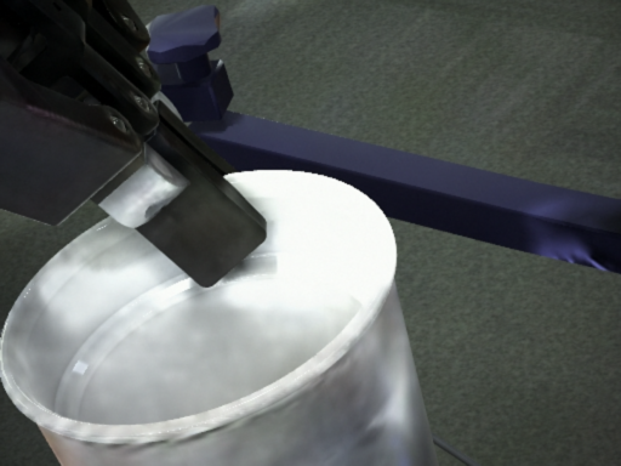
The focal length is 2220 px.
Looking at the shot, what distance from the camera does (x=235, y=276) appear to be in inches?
20.73

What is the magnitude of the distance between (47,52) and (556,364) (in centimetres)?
195.9

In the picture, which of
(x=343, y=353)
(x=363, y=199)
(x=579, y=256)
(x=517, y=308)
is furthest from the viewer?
(x=517, y=308)

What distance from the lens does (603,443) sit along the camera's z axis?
2289mm

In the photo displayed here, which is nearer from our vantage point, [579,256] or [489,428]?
[579,256]

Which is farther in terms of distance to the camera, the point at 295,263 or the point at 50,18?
the point at 295,263

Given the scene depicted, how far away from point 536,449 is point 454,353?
0.197m

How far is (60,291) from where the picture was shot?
20.11 inches

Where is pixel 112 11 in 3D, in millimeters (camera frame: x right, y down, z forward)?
(-47, -52, 524)

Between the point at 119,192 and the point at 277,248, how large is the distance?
46mm

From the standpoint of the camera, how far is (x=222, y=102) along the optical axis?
0.956 meters

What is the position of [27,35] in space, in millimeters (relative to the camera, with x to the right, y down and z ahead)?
(-62, -43, 481)

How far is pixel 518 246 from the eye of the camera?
0.872 meters

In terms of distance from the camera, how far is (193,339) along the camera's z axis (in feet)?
1.745

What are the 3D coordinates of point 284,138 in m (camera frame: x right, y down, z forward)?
(-0.011, -0.040, 0.943)

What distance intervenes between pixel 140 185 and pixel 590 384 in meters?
1.910

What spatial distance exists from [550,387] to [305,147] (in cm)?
148.2

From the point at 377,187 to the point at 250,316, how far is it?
379 mm

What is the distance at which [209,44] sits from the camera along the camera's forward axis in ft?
3.049

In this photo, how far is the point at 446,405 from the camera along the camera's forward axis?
2.396 m

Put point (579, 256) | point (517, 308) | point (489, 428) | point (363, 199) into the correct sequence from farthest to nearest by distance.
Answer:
1. point (517, 308)
2. point (489, 428)
3. point (579, 256)
4. point (363, 199)

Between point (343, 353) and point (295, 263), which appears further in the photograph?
point (295, 263)

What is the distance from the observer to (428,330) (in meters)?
2.507
